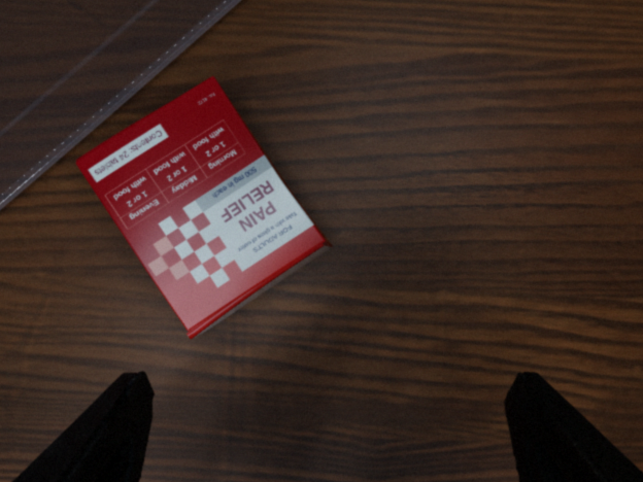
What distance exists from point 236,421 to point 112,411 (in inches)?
5.30

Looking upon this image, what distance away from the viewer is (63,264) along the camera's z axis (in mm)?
213

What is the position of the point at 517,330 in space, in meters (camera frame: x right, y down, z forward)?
(0.097, 0.044, 0.219)

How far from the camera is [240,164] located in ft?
0.614

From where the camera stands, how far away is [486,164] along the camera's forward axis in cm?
22.1

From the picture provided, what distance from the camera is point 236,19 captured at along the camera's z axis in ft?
0.718

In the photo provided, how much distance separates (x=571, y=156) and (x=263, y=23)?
6.57 inches

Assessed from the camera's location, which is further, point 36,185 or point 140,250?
point 36,185

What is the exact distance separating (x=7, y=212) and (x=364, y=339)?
18.2 cm

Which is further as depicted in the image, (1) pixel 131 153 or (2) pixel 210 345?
(2) pixel 210 345

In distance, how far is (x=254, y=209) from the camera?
0.187 metres

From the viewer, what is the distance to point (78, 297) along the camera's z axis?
21.3 cm

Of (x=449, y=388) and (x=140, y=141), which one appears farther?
(x=449, y=388)

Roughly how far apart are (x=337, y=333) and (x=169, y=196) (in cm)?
10.0

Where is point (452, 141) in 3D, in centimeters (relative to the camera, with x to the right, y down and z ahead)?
(6.5, -4.9, 22.1)

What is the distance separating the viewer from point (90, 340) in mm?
212

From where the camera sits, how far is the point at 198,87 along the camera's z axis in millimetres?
187

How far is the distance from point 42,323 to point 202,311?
90mm

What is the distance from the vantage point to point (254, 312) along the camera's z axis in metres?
0.215

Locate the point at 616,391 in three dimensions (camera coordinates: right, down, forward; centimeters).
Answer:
(14.6, 7.5, 22.0)

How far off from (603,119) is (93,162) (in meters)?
0.242
